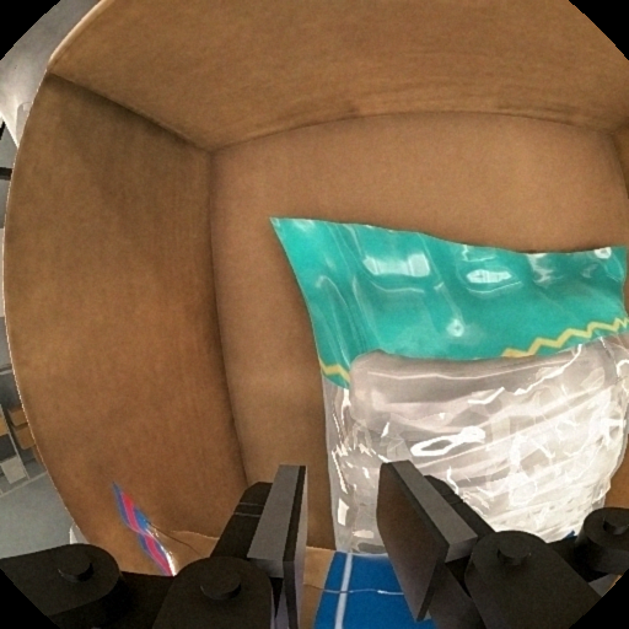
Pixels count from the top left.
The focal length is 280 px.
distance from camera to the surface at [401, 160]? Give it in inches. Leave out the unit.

4.4

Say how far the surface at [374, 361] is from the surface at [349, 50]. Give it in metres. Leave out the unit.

0.109

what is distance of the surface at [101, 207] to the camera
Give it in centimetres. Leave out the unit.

7.5

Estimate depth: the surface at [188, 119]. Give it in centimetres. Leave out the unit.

9.8

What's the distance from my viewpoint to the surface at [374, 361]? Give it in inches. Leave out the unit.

3.2

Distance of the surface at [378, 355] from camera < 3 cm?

No.

